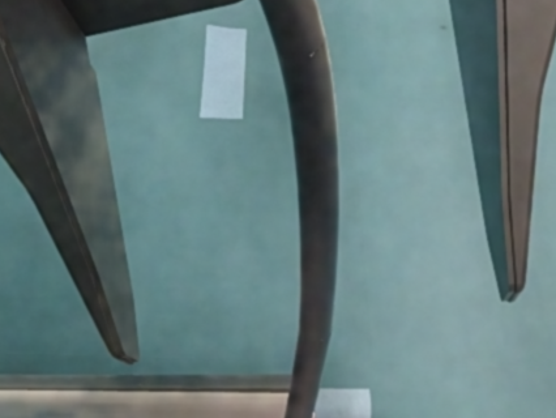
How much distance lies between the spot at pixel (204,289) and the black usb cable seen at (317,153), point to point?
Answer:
From the spot at pixel (204,289) to the black usb cable seen at (317,153) it is 9.1 in.
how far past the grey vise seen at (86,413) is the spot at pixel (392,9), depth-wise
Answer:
Seen from the camera, the spot at pixel (392,9) lies further off than the grey vise seen at (86,413) by about 7.9 in.
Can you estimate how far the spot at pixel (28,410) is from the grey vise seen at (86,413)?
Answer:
The vector from the grey vise seen at (86,413) to the spot at pixel (28,410) has a length of 0.6 in.
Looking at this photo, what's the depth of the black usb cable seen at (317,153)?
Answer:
From the viewpoint of this photo, the black usb cable seen at (317,153) is 2.7 in away.
